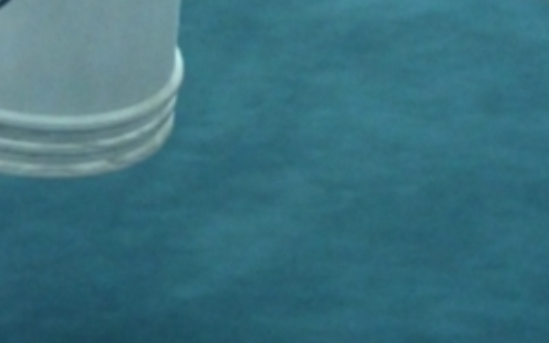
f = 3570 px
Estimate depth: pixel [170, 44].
803mm

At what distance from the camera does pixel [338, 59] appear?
1072mm

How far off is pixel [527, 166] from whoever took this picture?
991mm

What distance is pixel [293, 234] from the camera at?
933mm

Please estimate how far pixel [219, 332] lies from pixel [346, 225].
84mm

